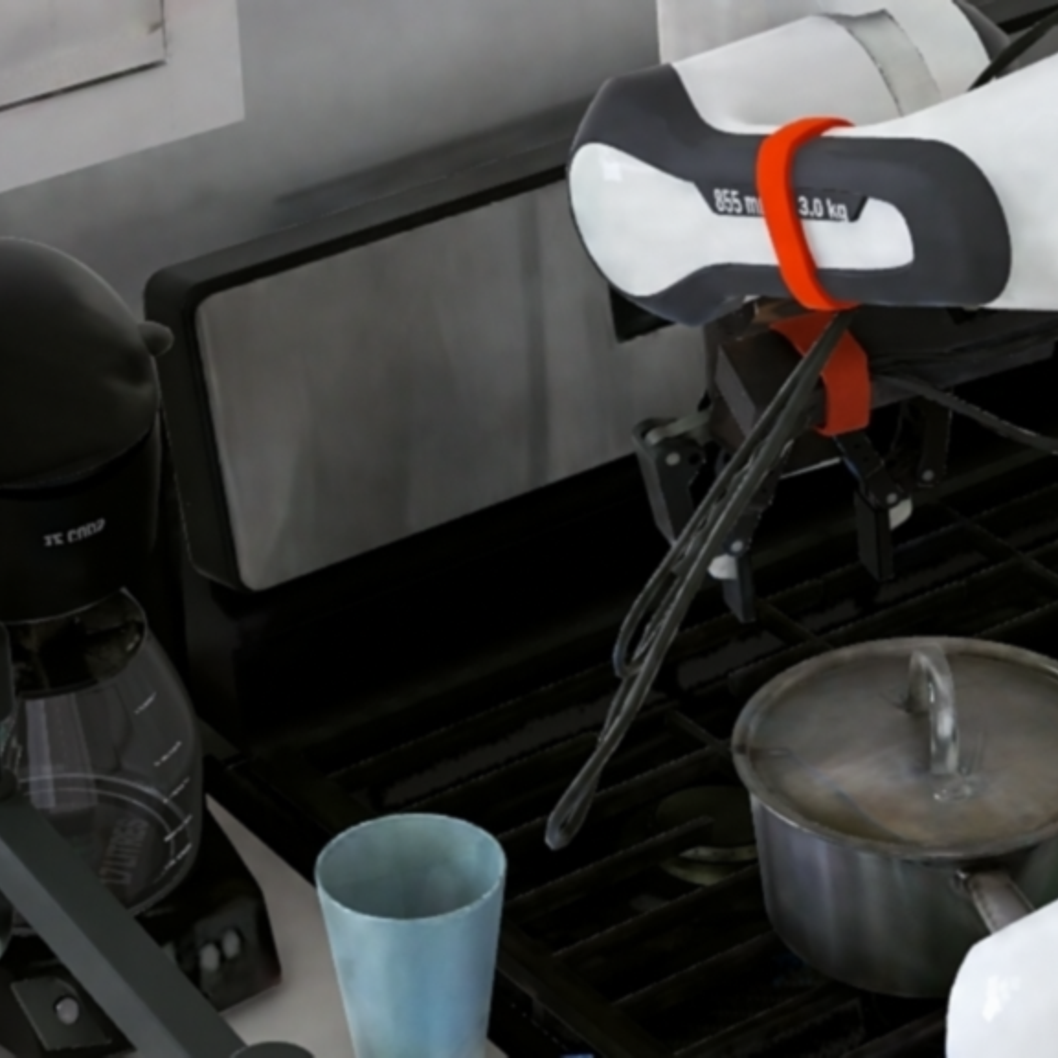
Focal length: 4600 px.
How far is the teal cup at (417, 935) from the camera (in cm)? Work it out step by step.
Actual size ≈ 7.8 cm
Opposite edges: (328, 935), (497, 935)
Apparent size = 497 - 328 = 169 px
Distance = focal length * actual size / apparent size = 4600 * 7.8 / 169 = 212.3 cm
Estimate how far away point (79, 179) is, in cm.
240.3
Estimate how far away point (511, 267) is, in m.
2.43
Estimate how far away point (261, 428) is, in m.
2.36
